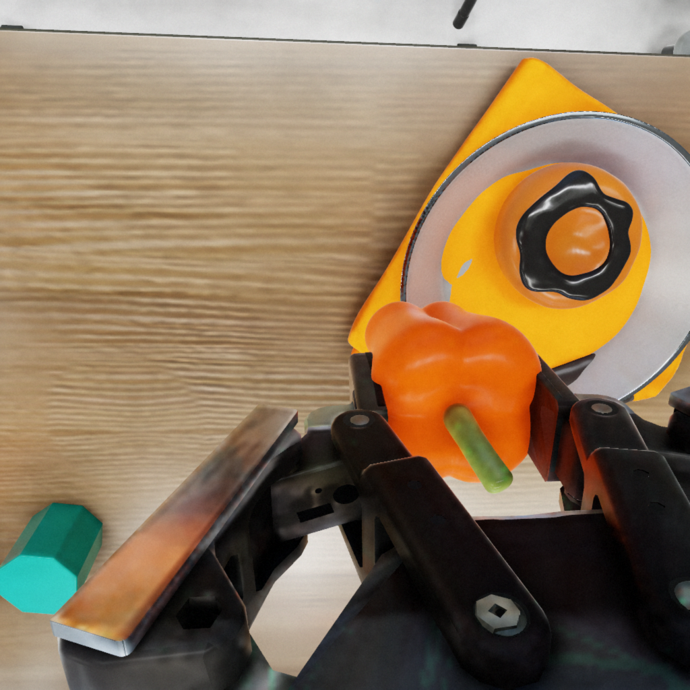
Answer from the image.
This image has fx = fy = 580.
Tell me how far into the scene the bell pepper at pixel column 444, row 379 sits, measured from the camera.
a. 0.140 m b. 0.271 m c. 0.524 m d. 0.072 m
a

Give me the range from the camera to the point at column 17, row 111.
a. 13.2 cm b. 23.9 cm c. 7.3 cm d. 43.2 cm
b

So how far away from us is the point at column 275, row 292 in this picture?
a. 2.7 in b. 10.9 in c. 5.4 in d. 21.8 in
b

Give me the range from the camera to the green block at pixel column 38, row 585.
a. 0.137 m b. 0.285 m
b

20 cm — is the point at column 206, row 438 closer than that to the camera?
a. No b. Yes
a

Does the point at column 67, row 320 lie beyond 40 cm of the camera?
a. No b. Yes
a

